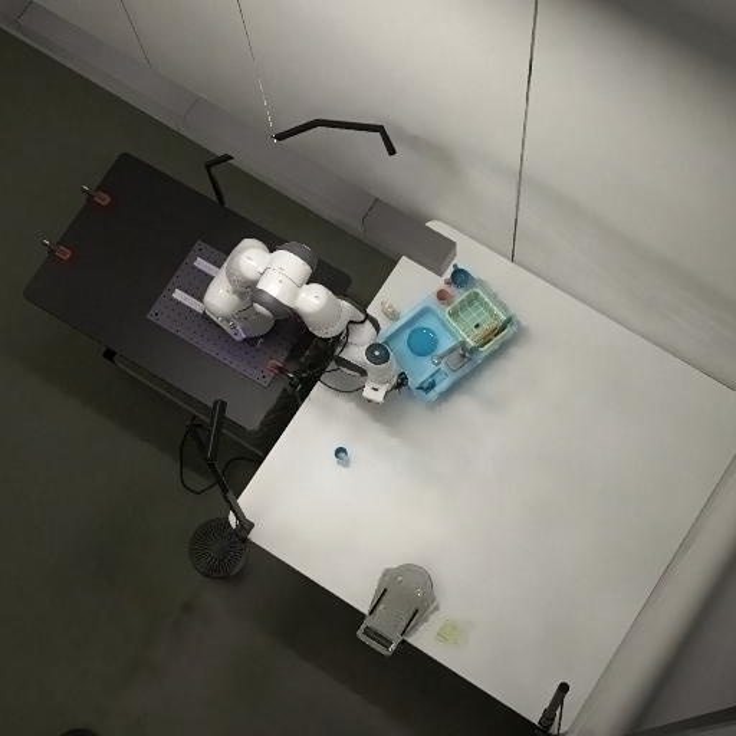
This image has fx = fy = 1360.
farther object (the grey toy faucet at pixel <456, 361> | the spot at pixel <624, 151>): The grey toy faucet at pixel <456, 361>.
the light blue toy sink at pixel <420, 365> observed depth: 14.1 ft.
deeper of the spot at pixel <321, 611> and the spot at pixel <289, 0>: The spot at pixel <321, 611>.
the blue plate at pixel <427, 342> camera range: 14.2 ft.
